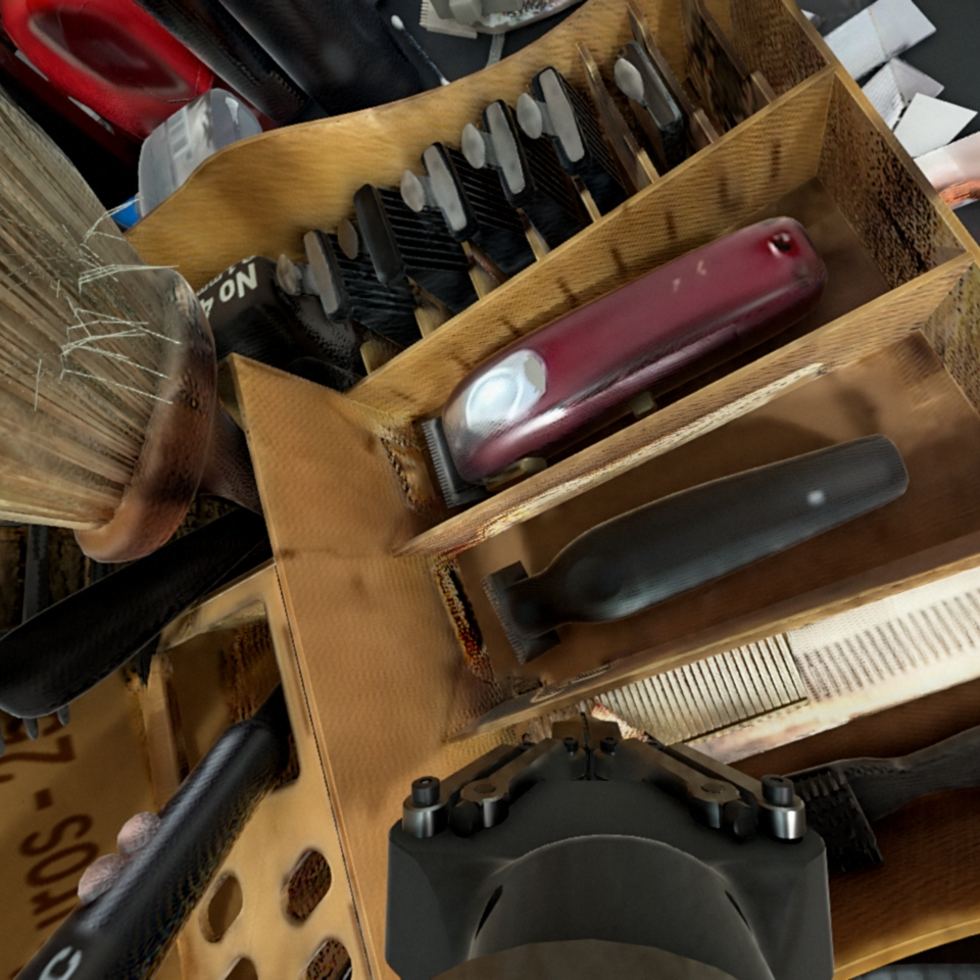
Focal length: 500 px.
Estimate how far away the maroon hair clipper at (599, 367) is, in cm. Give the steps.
Actual size ≈ 17.5 cm
Opposite edges: (433, 457), (817, 251)
Size in the image = √((817 − 433)² + (457 − 251)²) = 436 px
Depth = focal length × actual size / size in the image = 500 × 17.5 / 436 = 20.1 cm
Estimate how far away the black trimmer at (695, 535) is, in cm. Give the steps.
Actual size ≈ 15.3 cm
Opposite edges: (499, 621), (897, 448)
Size in the image = √((897 − 499)² + (621 − 448)²) = 434 px
Depth = focal length × actual size / size in the image = 500 × 15.3 / 434 = 17.6 cm
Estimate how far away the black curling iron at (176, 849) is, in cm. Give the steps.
Actual size ≈ 2.5 cm
Opposite edges: (130, 819), (216, 875)
Size in the image = √((216 − 130)² + (875 − 819)²) = 103 px
Depth = focal length × actual size / size in the image = 500 × 2.5 / 103 = 12.1 cm
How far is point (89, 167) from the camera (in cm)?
35.5
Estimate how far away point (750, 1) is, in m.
0.194
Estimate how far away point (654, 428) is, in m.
0.180
